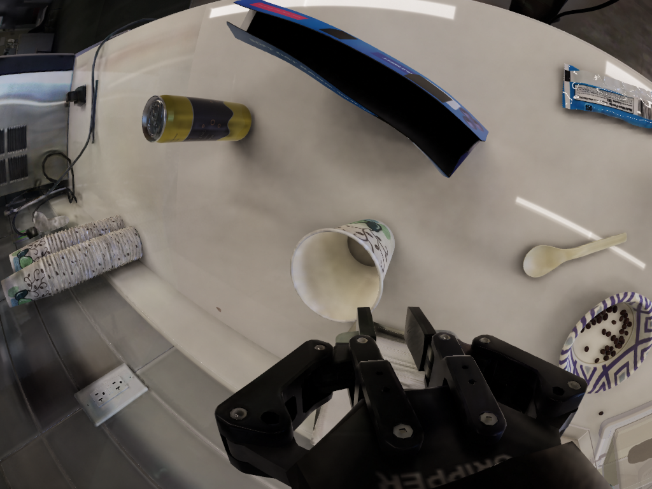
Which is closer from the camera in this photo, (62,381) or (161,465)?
(161,465)

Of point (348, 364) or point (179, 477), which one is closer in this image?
point (348, 364)

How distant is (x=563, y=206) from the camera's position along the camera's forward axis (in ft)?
0.75

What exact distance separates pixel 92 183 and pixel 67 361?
626mm

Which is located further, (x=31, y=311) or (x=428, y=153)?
(x=31, y=311)

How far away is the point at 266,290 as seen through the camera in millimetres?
443

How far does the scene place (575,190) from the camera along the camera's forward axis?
0.22 m

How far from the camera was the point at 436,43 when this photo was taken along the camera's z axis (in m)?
0.24

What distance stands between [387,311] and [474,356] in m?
0.25

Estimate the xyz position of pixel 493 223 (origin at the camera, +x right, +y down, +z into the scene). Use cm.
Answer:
(18.2, -2.2, 27.0)

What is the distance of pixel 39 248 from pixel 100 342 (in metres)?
0.29

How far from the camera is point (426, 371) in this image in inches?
4.73

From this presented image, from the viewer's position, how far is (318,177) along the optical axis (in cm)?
34.7

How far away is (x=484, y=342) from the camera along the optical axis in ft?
0.35

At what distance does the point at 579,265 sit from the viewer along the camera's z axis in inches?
9.12

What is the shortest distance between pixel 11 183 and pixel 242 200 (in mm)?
1098

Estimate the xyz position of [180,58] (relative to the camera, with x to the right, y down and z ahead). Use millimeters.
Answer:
(-265, -338, 392)
